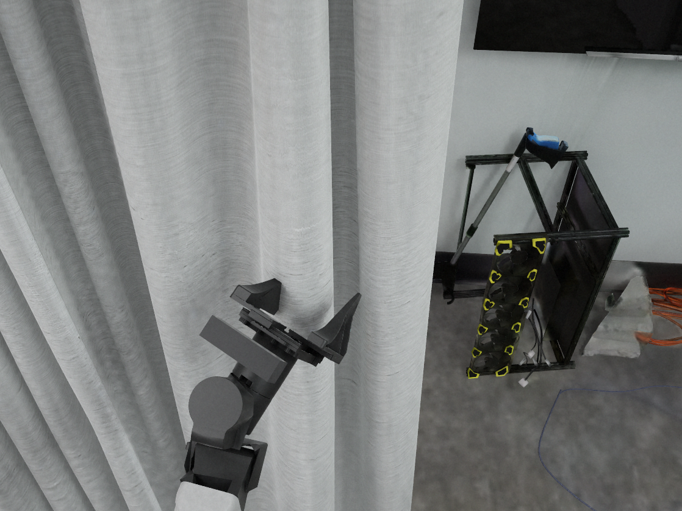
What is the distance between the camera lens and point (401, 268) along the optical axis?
884mm

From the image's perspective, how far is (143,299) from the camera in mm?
1186

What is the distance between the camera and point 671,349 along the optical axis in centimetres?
246.6

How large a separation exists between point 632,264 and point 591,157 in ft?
1.732

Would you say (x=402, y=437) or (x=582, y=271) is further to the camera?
(x=582, y=271)

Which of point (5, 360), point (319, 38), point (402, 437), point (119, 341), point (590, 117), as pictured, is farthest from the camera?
point (590, 117)

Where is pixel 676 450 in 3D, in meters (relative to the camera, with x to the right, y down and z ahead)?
(1.021, 0.594, 2.213)

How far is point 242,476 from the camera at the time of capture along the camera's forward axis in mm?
782

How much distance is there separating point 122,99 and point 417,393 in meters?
0.671

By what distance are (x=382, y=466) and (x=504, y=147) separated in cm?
124.5

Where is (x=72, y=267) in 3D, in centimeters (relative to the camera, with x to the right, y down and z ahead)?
(-38.7, 1.7, 104.4)

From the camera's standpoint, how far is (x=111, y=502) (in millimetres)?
1329

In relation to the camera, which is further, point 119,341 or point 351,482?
point 351,482

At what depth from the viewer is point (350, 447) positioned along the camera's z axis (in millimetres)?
1398

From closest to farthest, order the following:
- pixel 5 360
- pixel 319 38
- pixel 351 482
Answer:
pixel 319 38 → pixel 5 360 → pixel 351 482

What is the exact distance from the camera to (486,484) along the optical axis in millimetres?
2133

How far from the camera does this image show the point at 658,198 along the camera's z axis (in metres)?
2.318

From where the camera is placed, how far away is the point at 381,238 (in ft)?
2.756

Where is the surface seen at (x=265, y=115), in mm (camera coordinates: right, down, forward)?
(-73, -135, 697)

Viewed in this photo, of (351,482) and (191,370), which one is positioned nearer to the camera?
(191,370)

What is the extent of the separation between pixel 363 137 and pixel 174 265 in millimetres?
303

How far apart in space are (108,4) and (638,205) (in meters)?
2.062

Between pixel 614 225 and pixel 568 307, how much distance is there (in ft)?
1.345
